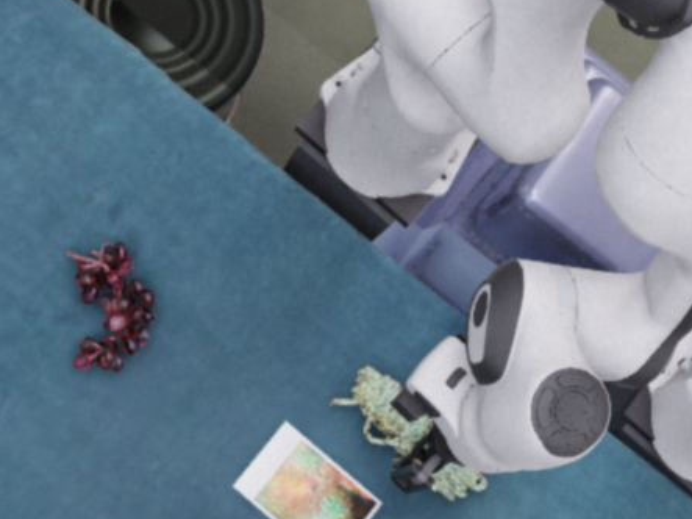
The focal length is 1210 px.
The distance between the lens and the photo card at (296,491) is 130.6 cm.
Between point (447,42) and point (389,122), the lens is nearest to point (447,42).
Of point (313,118) and point (599,366), the camera is closer to point (599,366).
From where the picture was taken, point (480,196) is about 153.9 cm away.
